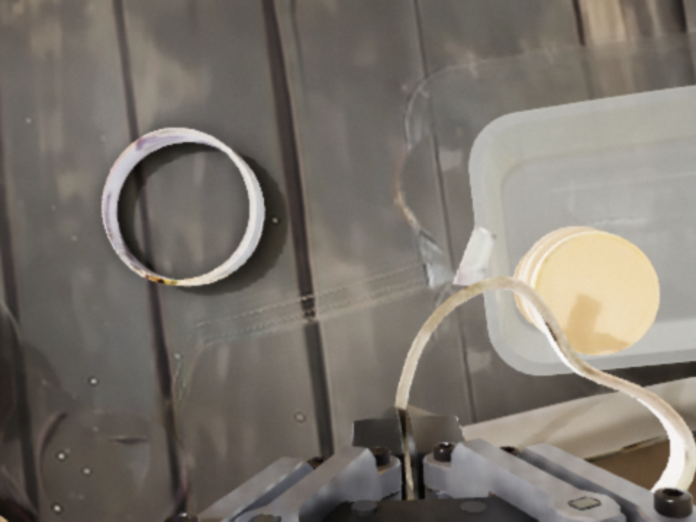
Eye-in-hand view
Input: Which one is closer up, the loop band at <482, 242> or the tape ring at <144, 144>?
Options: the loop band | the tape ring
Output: the loop band
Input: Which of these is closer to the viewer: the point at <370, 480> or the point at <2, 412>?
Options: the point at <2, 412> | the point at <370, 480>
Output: the point at <370, 480>
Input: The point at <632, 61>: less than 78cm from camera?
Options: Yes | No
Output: Yes
